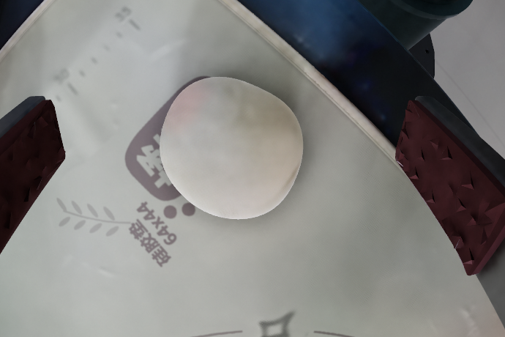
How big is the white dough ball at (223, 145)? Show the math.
Actual span ≈ 6.1 cm
Edge pixels: (164, 120), (296, 177)
Span in the image = √((296 - 164)² + (177 - 120)²) = 144 px
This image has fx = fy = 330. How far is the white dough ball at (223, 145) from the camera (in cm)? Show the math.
Distance = focal length · actual span / span in the image = 330 · 6.1 / 144 = 14.0 cm
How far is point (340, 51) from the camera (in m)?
0.17
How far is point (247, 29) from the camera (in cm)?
17.2
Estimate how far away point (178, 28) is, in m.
0.17
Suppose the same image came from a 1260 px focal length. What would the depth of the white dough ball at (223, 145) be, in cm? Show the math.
Distance = focal length · actual span / span in the image = 1260 · 6.1 / 144 = 53.4 cm
